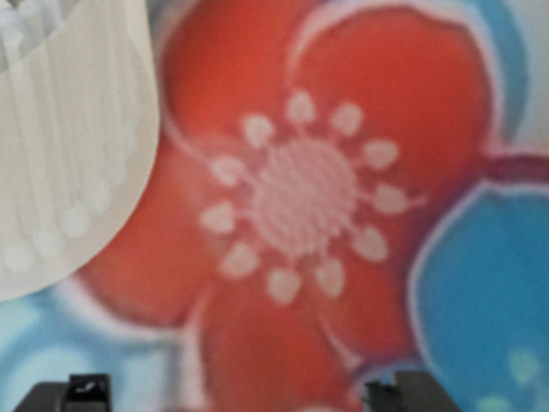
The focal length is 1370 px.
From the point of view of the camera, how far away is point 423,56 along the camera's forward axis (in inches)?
8.01

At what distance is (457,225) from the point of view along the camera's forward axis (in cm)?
19.5

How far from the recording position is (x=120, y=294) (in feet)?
0.625

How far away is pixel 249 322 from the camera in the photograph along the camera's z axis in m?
0.190

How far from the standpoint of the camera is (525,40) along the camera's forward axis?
20.5 cm

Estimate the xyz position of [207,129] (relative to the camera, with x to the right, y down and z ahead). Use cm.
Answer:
(-1.0, -1.1, 19.9)

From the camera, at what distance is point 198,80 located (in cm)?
20.1

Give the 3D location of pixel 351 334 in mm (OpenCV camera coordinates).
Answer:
(11, 17, 190)

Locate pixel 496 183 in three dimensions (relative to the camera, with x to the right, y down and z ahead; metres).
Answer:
(0.032, -0.003, 0.197)

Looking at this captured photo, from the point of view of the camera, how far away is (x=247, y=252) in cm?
19.3

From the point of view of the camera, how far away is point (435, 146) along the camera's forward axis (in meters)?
0.199

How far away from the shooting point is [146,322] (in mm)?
189

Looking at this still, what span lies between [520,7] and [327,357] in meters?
0.062
